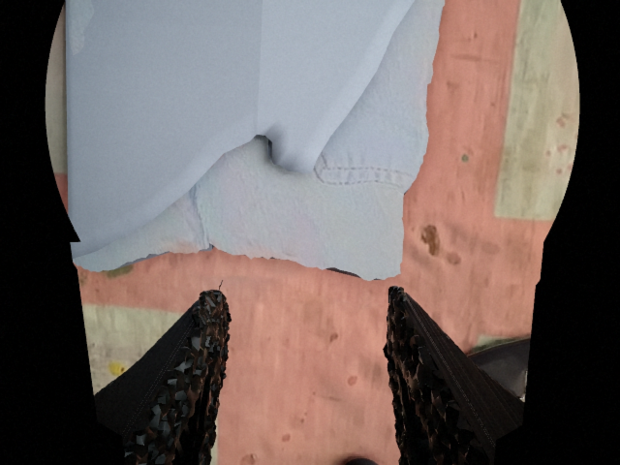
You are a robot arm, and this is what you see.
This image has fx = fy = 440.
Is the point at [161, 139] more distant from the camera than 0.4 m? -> No.
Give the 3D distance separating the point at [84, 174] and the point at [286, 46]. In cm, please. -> ~11.8 cm.
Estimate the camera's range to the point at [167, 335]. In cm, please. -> ~8.8 cm.
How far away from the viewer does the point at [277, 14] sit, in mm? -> ~204 mm.
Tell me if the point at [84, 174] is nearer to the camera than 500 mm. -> Yes.
